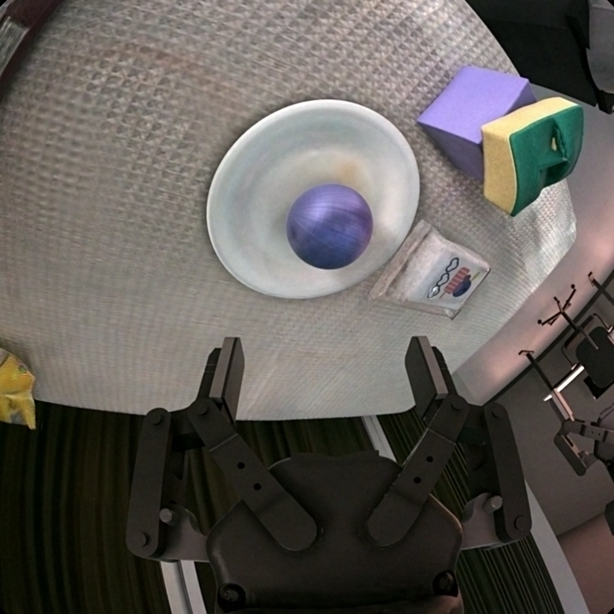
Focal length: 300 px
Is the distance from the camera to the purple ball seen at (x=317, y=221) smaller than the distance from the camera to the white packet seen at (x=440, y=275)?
yes
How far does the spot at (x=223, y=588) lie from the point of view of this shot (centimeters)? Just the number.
5.7
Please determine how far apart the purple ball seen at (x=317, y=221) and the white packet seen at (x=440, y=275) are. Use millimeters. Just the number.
174
